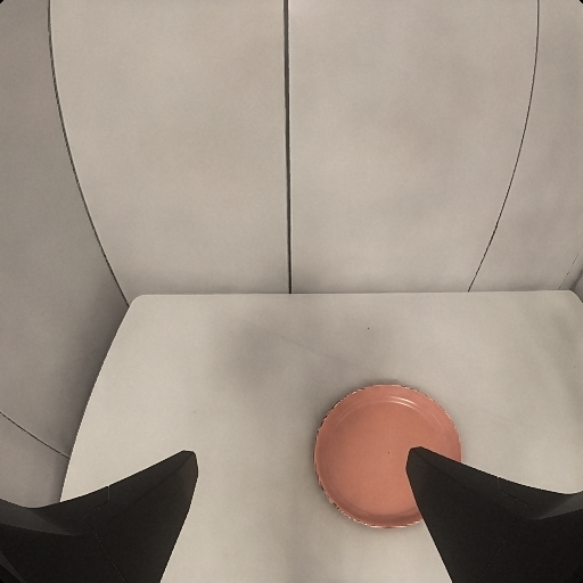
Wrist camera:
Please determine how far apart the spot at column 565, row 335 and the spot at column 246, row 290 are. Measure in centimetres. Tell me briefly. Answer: They're about 75.5cm apart.
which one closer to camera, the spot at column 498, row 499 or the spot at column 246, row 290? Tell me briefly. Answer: The spot at column 498, row 499, I think.
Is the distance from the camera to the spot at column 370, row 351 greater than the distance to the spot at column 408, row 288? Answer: nope
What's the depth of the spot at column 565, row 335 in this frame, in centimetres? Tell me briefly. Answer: 43.9cm or so.
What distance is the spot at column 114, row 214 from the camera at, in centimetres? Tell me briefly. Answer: The camera is 44.9cm from the spot at column 114, row 214.
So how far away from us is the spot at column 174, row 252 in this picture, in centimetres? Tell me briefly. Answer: Estimated at 50.1cm.
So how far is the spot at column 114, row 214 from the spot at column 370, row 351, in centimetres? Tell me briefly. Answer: roughly 52.6cm
